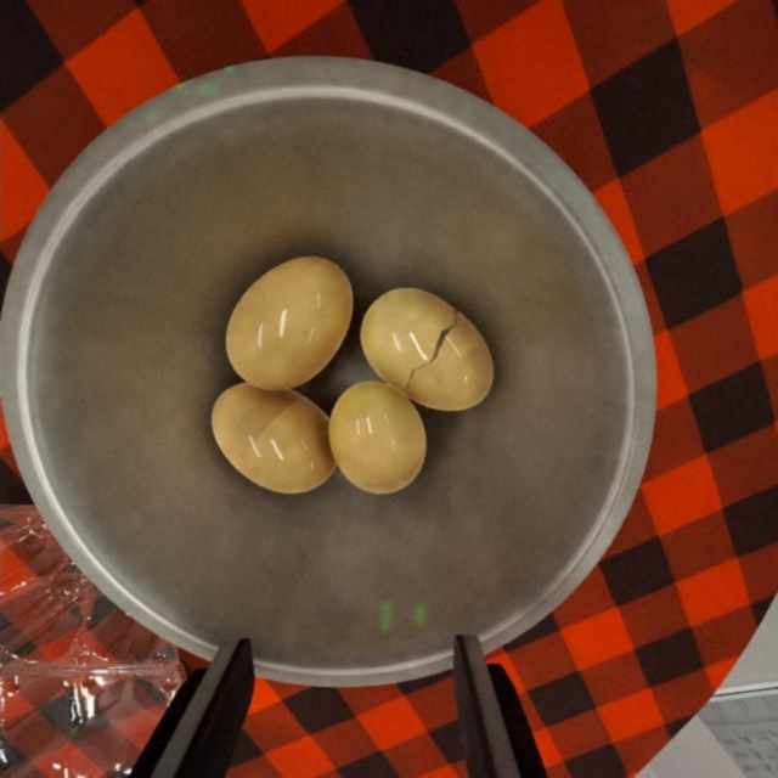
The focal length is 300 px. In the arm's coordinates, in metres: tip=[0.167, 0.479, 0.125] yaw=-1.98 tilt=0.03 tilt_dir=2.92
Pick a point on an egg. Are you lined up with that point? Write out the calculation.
Egg: at (379, 418)
Where the gripper would land: (368, 505)
Offset right in the picture: about 0.008 m
Offset up in the picture: about 0.064 m
Picture right, in the arm's axes = (cos(yaw), sin(yaw)) = (cos(-1.98), sin(-1.98)) = (-0.398, -0.917)
Picture up, in the arm's axes = (-sin(yaw), cos(yaw)) = (0.917, -0.398)
Move = offset right * picture right + offset up * picture up = 0.008 * (-0.398, -0.917) + 0.064 * (0.917, -0.398) = (0.056, -0.033) m
New position = tip + move = (0.167, 0.479) + (0.056, -0.033) = (0.223, 0.446) m
Length of the move = sqrt(0.056^2 + (-0.033)^2) = 0.065 m
Lined up (within 0.02 m)? 0.065 >= 0.02, so no
